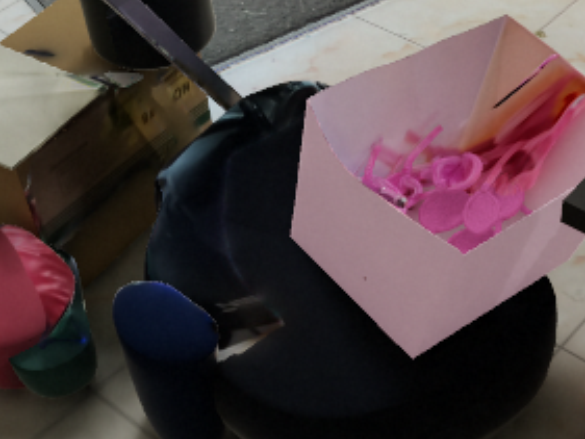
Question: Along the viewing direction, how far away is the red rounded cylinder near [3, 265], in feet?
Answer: 4.5 feet

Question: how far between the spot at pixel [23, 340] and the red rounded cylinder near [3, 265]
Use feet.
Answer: 0.3 feet

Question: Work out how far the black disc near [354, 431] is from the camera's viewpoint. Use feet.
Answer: 3.8 feet

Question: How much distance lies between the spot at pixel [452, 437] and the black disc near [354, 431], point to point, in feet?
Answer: 0.4 feet

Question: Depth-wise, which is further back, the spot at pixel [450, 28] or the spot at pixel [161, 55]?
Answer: the spot at pixel [450, 28]

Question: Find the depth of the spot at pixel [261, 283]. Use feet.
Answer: 4.2 feet

